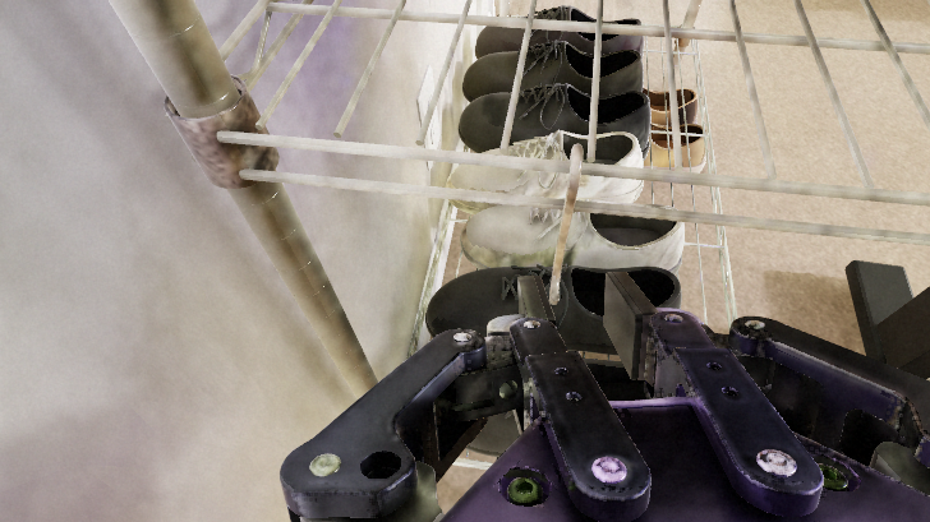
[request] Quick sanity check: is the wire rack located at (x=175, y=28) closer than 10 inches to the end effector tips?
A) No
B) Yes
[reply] B
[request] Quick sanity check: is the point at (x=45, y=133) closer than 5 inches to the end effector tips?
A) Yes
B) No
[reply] B
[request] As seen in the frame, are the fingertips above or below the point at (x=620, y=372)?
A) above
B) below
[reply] A
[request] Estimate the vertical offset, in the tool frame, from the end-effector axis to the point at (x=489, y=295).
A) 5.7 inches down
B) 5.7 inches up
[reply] A
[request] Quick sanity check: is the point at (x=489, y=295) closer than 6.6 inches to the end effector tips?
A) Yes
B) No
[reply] B
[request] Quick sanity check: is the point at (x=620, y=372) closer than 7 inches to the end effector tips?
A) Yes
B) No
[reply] B
